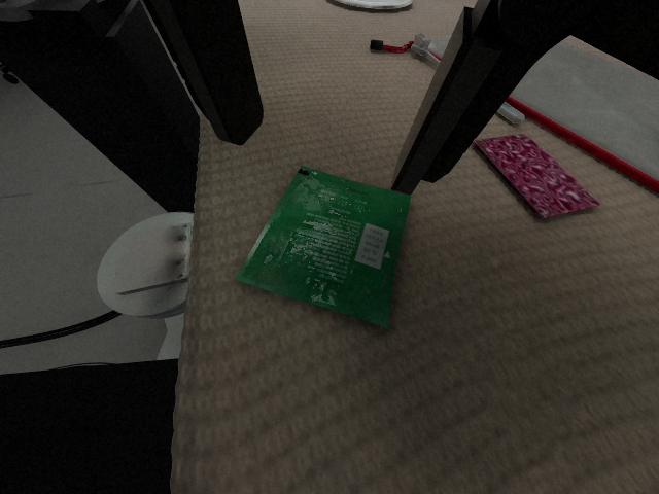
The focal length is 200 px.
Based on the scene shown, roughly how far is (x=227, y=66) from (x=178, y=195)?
0.53 metres

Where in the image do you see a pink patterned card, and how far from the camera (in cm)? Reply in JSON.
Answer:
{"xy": [568, 196], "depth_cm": 14.9}

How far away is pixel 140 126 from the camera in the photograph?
1.071 feet

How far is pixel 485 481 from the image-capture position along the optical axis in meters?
0.08

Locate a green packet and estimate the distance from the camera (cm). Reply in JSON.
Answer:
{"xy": [305, 235], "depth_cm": 12.0}

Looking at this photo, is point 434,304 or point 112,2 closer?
point 434,304

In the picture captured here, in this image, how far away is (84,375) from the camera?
0.15 meters

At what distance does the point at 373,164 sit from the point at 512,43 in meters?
0.13

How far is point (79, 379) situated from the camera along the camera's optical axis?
0.15 meters

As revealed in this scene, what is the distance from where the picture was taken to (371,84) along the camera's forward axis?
0.718 ft

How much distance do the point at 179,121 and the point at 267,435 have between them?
0.49 meters

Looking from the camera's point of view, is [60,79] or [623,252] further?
[60,79]

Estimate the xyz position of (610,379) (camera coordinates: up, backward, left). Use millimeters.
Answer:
(-67, -99, -142)

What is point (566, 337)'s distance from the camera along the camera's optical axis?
10.7 centimetres

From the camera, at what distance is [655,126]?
205mm

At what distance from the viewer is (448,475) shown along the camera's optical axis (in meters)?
0.08

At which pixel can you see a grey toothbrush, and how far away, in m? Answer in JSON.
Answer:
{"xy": [420, 38], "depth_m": 0.242}

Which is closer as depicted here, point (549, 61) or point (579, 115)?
point (579, 115)

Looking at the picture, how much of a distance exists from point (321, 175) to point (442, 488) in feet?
0.56

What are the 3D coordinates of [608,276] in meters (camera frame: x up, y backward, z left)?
(-0.019, -0.125, -0.178)
